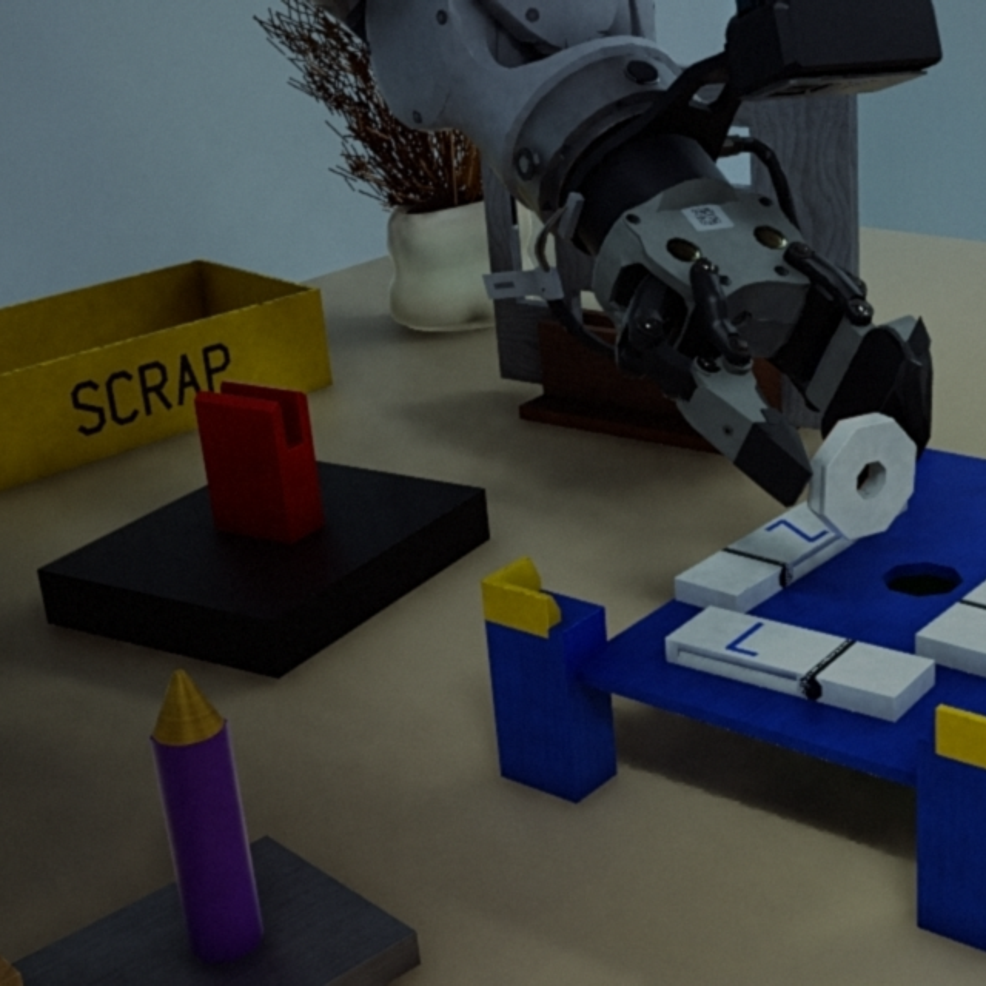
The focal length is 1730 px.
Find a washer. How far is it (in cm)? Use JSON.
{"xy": [829, 466], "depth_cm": 56.4}
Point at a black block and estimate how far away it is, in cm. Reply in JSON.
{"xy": [278, 533], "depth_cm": 75.6}
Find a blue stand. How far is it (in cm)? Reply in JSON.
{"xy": [960, 772], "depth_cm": 49.3}
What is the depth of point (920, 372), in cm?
58.1
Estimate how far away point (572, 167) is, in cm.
63.8
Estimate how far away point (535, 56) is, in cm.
67.4
